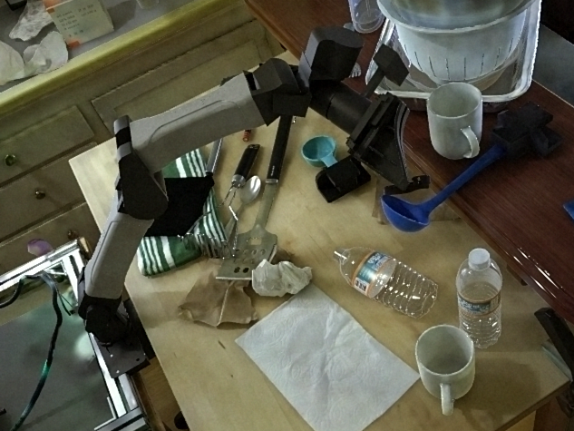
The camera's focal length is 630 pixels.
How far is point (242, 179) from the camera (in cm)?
128.1
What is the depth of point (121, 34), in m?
1.77
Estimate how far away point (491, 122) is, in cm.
105.6
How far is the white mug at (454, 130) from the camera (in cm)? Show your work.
Physical size ≈ 11.7 cm
Opposite edges: (454, 82), (454, 159)
Size in pixels = 159 - 82 = 77 px
Depth = focal length * physical size / size in pixels = 630 * 11.7 / 77 = 95.7 cm
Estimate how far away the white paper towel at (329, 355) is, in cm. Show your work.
Physical size ≈ 17.3 cm
Opposite edges: (285, 399), (361, 325)
Size in pixels = sqrt((361 - 285)^2 + (399 - 325)^2) = 106 px
Depth = focal length * physical size / size in pixels = 630 * 17.3 / 106 = 102.8 cm
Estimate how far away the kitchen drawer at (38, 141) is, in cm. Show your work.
Physical size ≈ 11.0 cm
Opposite edges: (31, 126), (47, 159)
Size in pixels = sqrt((47 - 31)^2 + (159 - 126)^2) = 37 px
Depth = focal length * physical size / size in pixels = 630 * 11.0 / 37 = 187.3 cm
